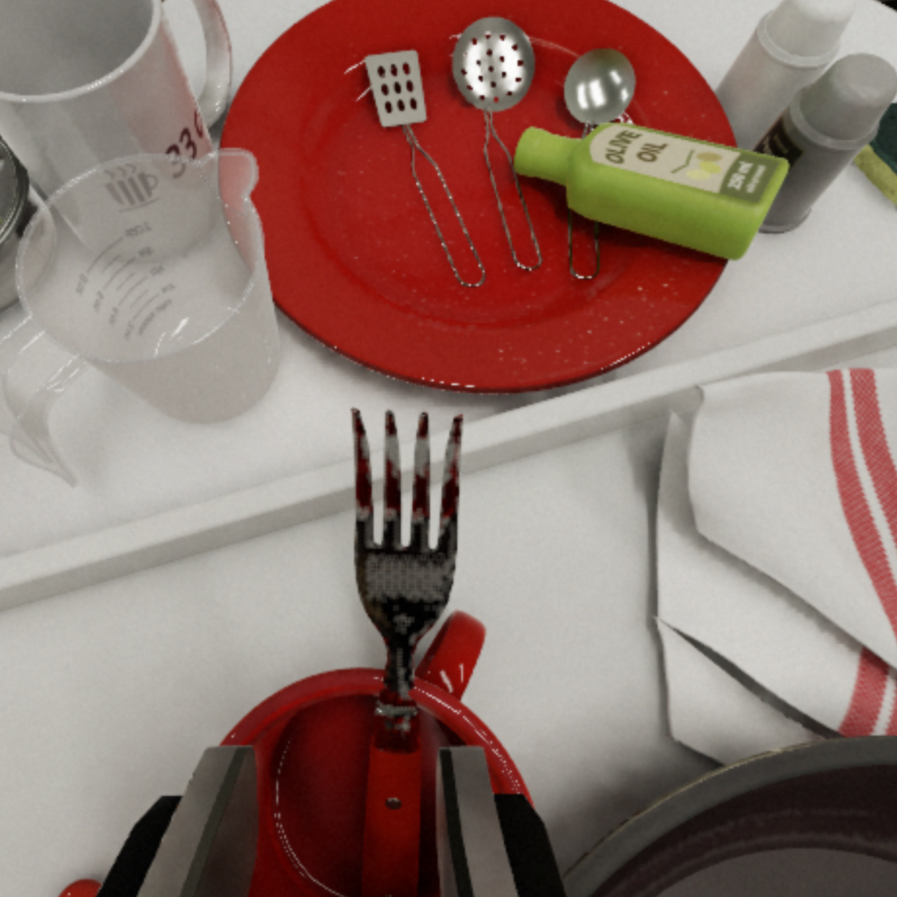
1. Is the fork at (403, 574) on the gripper's line, within 4 cm? Yes or no?
Yes.
2. Is the point at (718, 773) on the gripper's line, within 5 cm? Yes or no?
No.
3. tool tip to the white mug located at (53, 35), distance please
In cm, please. A rough figure will do.
My estimate: 32 cm.
